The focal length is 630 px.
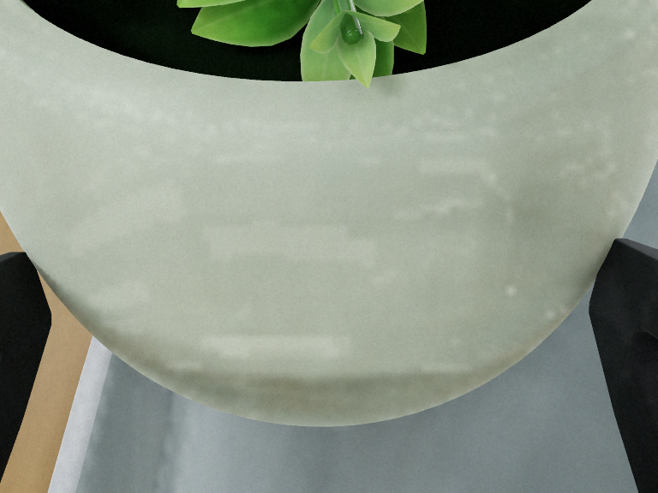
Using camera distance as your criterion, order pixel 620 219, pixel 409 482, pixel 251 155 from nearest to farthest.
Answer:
pixel 251 155 → pixel 620 219 → pixel 409 482

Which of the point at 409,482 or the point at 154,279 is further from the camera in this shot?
the point at 409,482

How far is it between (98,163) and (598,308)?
7.5 cm

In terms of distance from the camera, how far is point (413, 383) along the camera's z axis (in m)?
0.090

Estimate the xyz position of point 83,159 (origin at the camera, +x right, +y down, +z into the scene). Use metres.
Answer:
(-0.025, -0.009, 0.066)

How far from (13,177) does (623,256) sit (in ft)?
0.265

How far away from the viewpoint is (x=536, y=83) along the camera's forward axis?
61 mm

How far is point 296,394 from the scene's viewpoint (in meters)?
0.089

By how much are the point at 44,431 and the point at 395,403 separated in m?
0.121

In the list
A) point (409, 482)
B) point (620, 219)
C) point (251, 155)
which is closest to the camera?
point (251, 155)

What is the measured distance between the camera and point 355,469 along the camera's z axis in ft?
0.532

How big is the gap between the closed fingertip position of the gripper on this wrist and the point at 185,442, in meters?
0.090

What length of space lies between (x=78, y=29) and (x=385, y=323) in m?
0.056

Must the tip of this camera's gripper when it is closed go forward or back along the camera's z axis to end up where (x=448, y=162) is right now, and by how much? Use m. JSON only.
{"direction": "back", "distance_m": 0.038}

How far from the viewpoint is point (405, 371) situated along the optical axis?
8.6 cm

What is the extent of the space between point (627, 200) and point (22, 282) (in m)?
0.088

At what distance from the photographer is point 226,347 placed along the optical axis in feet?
0.265

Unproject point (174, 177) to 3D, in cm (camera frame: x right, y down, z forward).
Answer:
(-1.5, -0.7, 6.3)

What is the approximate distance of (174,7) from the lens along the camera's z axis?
8.5 centimetres

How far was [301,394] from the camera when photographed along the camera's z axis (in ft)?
0.293

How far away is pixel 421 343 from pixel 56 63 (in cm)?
5.3

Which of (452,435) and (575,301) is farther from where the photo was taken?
(452,435)

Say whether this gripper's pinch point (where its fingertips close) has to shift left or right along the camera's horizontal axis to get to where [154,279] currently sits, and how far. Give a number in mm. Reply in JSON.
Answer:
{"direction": "left", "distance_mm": 18}

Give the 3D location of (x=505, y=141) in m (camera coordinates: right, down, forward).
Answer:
(0.018, -0.011, 0.062)

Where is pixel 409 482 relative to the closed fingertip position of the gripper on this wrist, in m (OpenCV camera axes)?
(0.022, 0.055, 0.060)

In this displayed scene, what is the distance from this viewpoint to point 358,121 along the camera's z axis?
59mm
